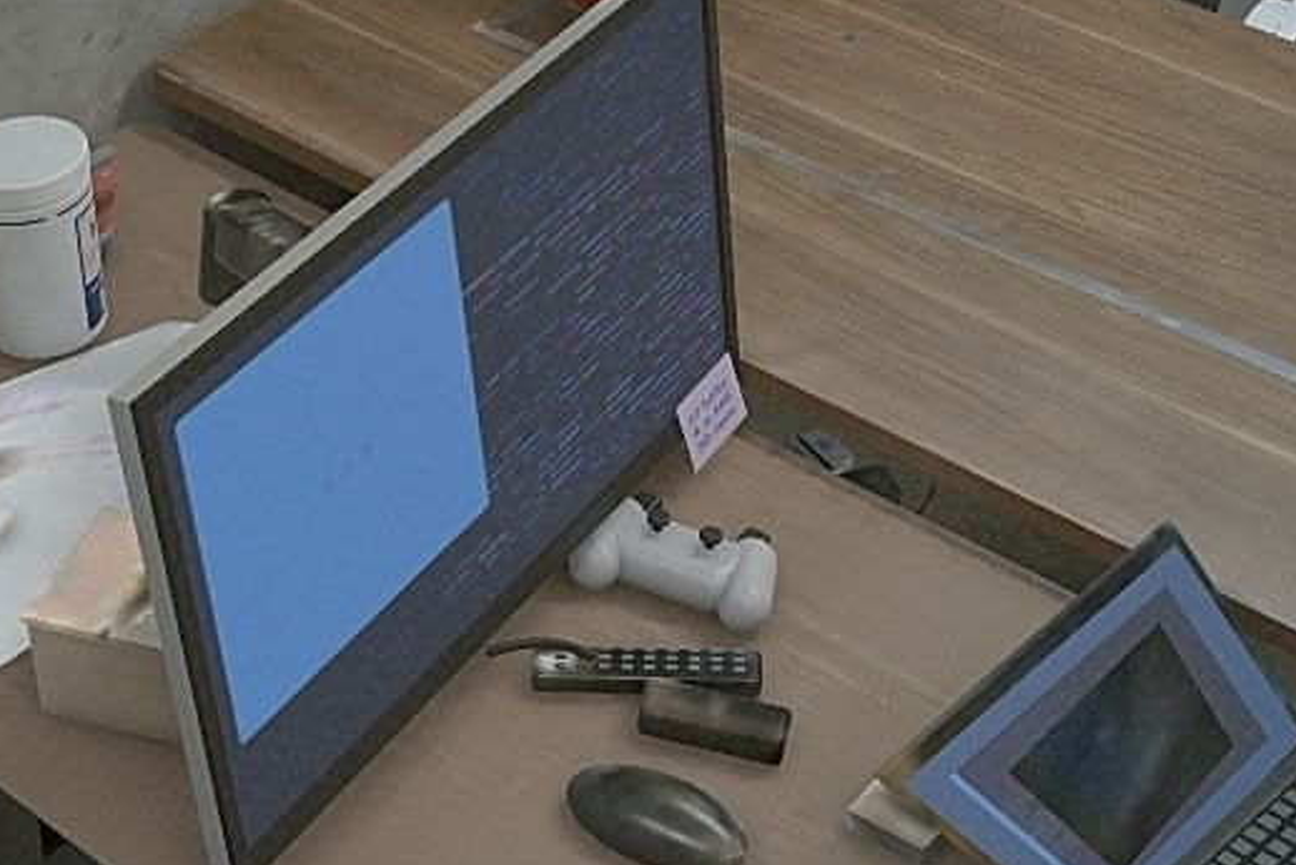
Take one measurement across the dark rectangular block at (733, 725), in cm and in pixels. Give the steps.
Actual size ≈ 11.0 cm
Endpoints: (639, 702), (789, 739)
Size in the image = √((789 - 639)² + (739 - 702)²) = 154 px
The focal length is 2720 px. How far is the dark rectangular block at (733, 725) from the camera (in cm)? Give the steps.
Depth = focal length · actual size / size in the image = 2720 · 11.0 / 154 = 194.3 cm
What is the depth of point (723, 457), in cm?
222.5
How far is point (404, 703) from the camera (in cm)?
190.9
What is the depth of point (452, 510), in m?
1.909
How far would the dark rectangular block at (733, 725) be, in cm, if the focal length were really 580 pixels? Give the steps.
Depth = focal length · actual size / size in the image = 580 · 11.0 / 154 = 41.4 cm
